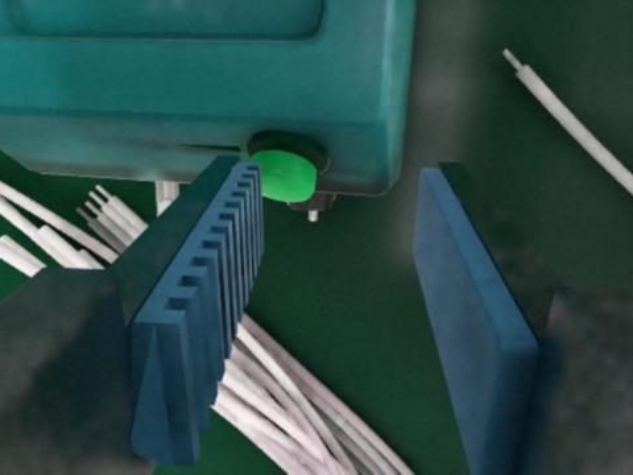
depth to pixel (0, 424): 1 inch
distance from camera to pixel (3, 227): 8 inches
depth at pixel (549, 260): 6 inches
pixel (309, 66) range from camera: 4 inches
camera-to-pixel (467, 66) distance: 6 inches
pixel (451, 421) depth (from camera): 8 inches
